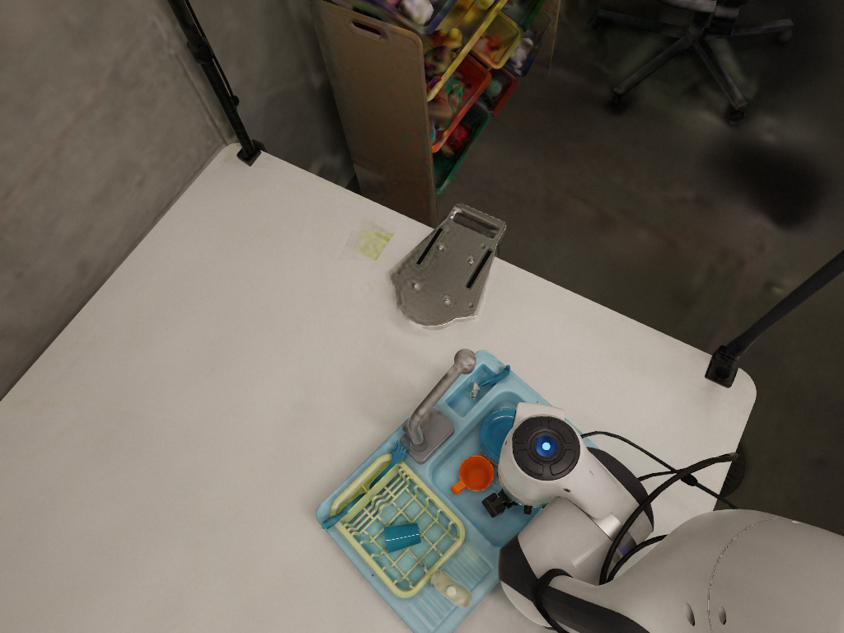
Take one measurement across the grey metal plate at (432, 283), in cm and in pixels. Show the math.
True span ≈ 17.1 cm
Edge pixels: (407, 254), (487, 282)
Apparent span = sqrt((487 - 407)^2 + (282 - 254)^2) = 85 px
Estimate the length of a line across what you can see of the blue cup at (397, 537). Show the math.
True span ≈ 5.4 cm
Edge pixels: (385, 540), (420, 534)
Apparent span = sqrt((420 - 385)^2 + (540 - 534)^2) = 36 px
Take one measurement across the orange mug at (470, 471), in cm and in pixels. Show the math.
True span ≈ 5.5 cm
Edge pixels: (468, 457), (473, 491)
Apparent span = sqrt((473 - 468)^2 + (491 - 457)^2) = 34 px
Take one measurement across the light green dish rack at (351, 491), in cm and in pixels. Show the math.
True span ≈ 14.1 cm
Edge pixels: (363, 558), (432, 491)
Apparent span = sqrt((432 - 363)^2 + (558 - 491)^2) = 96 px
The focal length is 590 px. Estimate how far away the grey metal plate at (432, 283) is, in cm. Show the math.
Distance = focal length * true span / apparent span = 590 * 17.1 / 85 = 118.7 cm
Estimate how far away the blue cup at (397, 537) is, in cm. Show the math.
Distance = focal length * true span / apparent span = 590 * 5.4 / 36 = 88.5 cm
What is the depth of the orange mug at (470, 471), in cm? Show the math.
Distance = focal length * true span / apparent span = 590 * 5.5 / 34 = 95.4 cm
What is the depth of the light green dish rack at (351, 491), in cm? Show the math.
Distance = focal length * true span / apparent span = 590 * 14.1 / 96 = 86.7 cm
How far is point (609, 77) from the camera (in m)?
2.325
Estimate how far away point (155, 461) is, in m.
1.071
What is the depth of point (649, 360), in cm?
107.8
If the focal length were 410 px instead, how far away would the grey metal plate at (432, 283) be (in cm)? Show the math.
Distance = focal length * true span / apparent span = 410 * 17.1 / 85 = 82.5 cm
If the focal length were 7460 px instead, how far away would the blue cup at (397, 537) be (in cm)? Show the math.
Distance = focal length * true span / apparent span = 7460 * 5.4 / 36 = 1119.0 cm
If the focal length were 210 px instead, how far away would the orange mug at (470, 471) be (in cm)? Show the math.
Distance = focal length * true span / apparent span = 210 * 5.5 / 34 = 34.0 cm
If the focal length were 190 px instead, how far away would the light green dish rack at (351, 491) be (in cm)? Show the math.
Distance = focal length * true span / apparent span = 190 * 14.1 / 96 = 27.9 cm
